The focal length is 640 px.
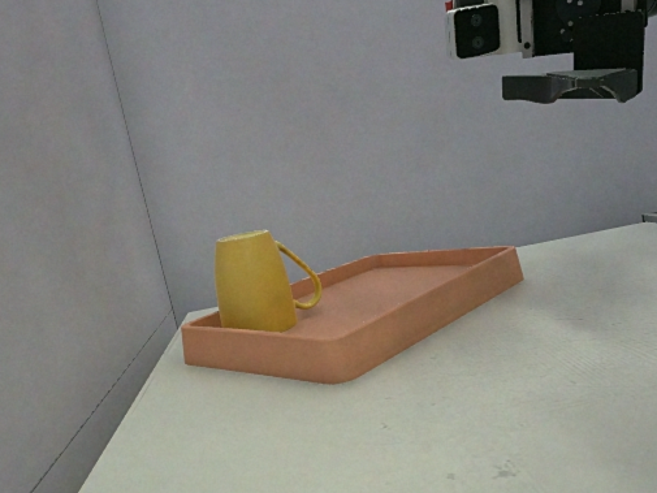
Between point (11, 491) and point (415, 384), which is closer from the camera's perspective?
point (11, 491)

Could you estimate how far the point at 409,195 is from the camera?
1028 millimetres

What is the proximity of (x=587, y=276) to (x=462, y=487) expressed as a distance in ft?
1.506

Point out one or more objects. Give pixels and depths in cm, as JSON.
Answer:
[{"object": "salmon tray", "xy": [407, 308], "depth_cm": 60.2}, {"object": "yellow mug", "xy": [242, 282], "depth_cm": 64.4}]

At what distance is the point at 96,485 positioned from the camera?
1.390ft

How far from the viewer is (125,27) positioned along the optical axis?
0.971m

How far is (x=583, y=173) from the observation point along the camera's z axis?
1046 mm

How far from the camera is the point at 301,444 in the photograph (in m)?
0.432

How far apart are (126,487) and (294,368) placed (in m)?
0.187

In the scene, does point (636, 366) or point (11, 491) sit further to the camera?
point (636, 366)

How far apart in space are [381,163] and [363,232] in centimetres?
11.2

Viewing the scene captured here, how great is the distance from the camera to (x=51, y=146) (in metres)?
0.626

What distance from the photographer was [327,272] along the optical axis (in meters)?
0.850

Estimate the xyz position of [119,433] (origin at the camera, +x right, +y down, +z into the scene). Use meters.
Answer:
(-0.170, 0.152, 0.512)

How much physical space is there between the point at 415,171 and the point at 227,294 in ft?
1.555

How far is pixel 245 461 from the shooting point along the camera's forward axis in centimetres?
42.2

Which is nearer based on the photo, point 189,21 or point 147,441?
point 147,441

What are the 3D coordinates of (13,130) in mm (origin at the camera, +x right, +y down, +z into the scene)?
(-268, -98, 541)
